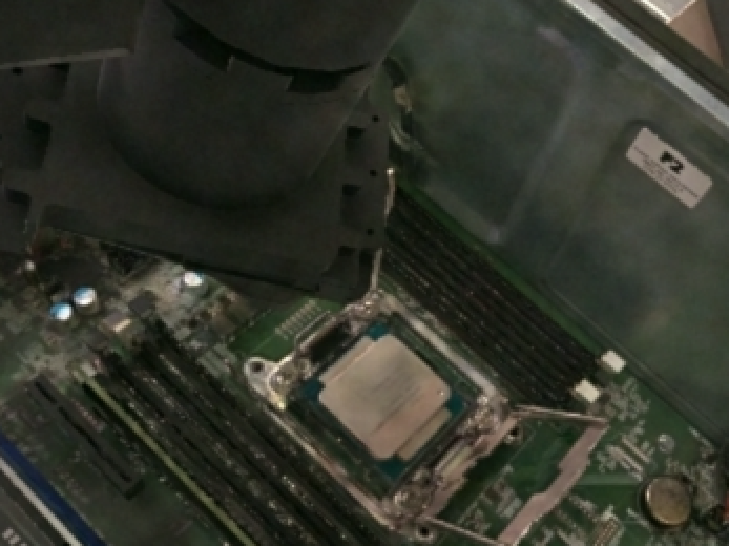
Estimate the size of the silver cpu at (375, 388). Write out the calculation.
Actual span ≈ 5.1 cm
Edges: (341, 355), (430, 443)
Span in pixels = sqrt((430 - 341)^2 + (443 - 355)^2) = 125 px
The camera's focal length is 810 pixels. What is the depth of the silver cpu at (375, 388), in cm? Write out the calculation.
Depth = focal length * actual span / span in pixels = 810 * 5.1 / 125 = 33.0 cm
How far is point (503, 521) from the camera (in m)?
0.322
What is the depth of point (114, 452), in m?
0.289
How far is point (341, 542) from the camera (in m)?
0.297
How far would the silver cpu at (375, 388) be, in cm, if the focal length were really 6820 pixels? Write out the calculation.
Depth = focal length * actual span / span in pixels = 6820 * 5.1 / 125 = 278.3 cm
